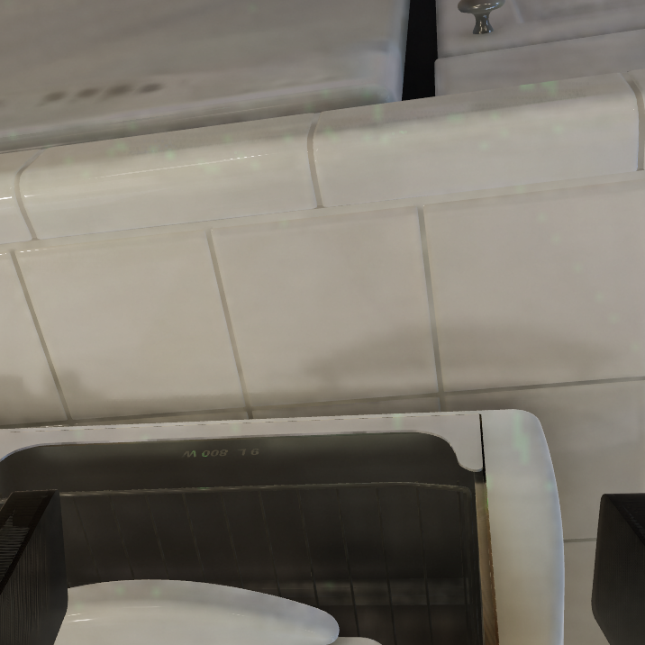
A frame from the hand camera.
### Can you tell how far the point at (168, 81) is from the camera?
61.6cm.

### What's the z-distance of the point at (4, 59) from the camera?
76.9cm.

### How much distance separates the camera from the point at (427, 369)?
53.8cm.

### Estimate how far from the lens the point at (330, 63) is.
59.0cm.

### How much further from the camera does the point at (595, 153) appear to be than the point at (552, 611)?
8.2cm.

